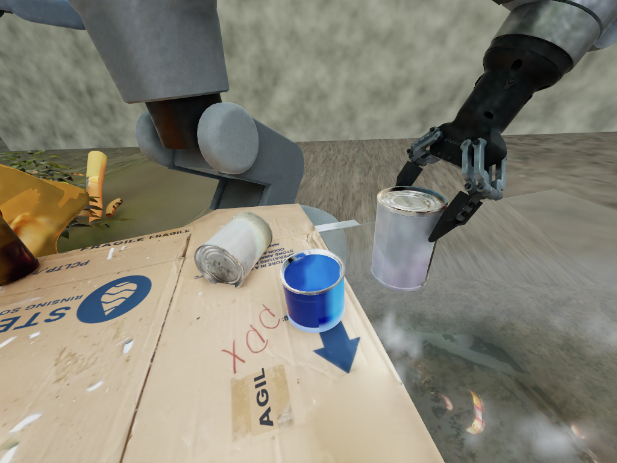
Prompt: Which would the camera see as farther away: the bare grey can at column 223, row 253 or the open blue can at column 317, row 296?
Response: the bare grey can

Prompt: Which would the camera see as farther away: the surface at column 140, row 63 or the surface at column 26, row 179?
Response: the surface at column 26, row 179

Prompt: Which would the camera see as farther away: the surface at column 319, row 287 or the surface at column 491, row 148?
Response: the surface at column 319, row 287

Prompt: Which would the camera see as farther away: the surface at column 115, row 369 or the surface at column 215, row 72?
Response: the surface at column 215, row 72

Prompt: Estimate the distance that separates the bare grey can at column 223, row 253 and the open blue can at column 317, row 296.
Response: 147mm

